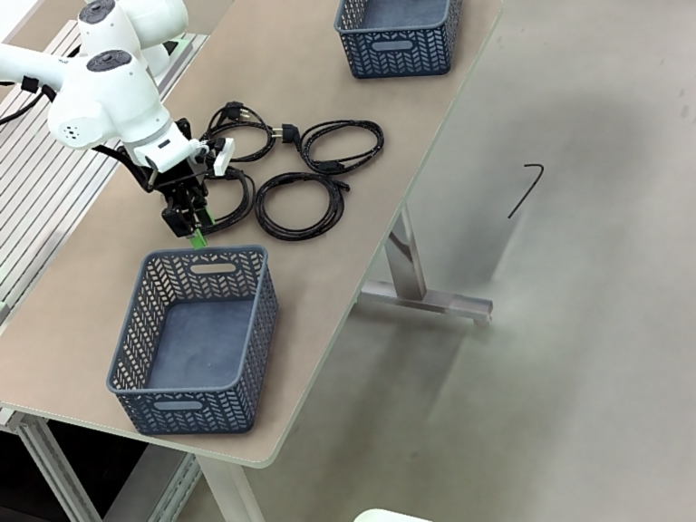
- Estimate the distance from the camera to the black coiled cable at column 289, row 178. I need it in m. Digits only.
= 2.63
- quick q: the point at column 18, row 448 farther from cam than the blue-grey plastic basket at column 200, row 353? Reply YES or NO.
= YES
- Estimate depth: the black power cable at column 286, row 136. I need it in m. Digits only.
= 2.68
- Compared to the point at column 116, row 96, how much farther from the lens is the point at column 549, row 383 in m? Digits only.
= 1.18
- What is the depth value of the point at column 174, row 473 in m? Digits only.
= 3.20
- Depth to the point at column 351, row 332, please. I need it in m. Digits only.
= 3.56
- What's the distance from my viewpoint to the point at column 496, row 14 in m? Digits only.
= 2.87
